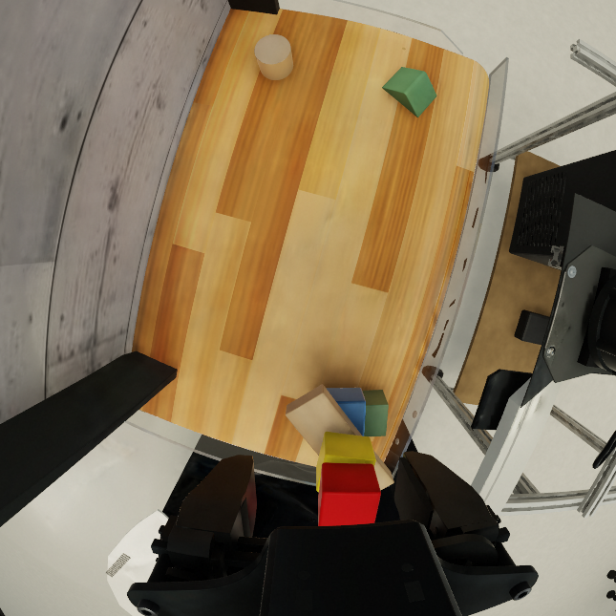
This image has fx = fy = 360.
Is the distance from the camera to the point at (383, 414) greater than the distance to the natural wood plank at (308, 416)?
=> yes
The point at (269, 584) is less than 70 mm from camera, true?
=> yes
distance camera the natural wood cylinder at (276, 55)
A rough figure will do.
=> It's roughly 22 cm from the lens.
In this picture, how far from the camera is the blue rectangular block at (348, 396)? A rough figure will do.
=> Around 24 cm.
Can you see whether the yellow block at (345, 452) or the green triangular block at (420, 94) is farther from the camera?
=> The green triangular block is more distant.
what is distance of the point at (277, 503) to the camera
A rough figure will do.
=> It's roughly 40 cm from the lens.
